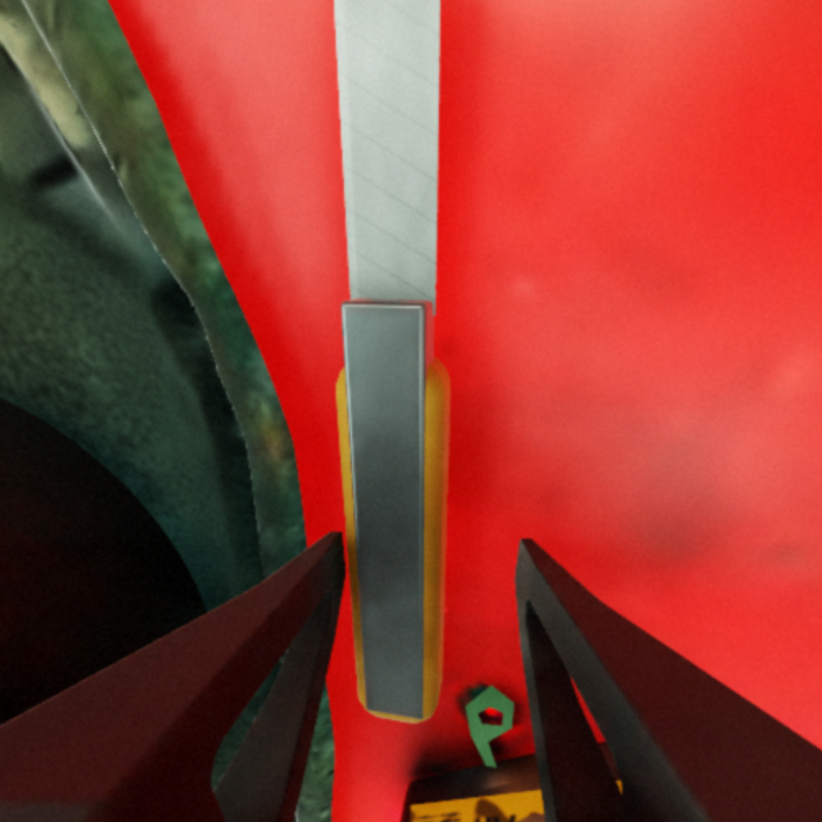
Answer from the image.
the flat scraper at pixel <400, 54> distance (gripper tips): 4.0 inches
gripper-frame in-plane end effector move to pixel <107, 462>: 3.6 inches left and 0.6 inches up
hand-frame displacement to pixel <405, 164>: 0.2 inches left, 3.4 inches up and 0.3 inches forward
lateral correction for pixel <4, 128>: left
Aim at pixel <4, 128> image vertical direction: up
pixel <4, 128> along-axis offset from the jaw tips: 1.0 inches
pixel <107, 462> approach depth from the jaw tips: 0.7 inches
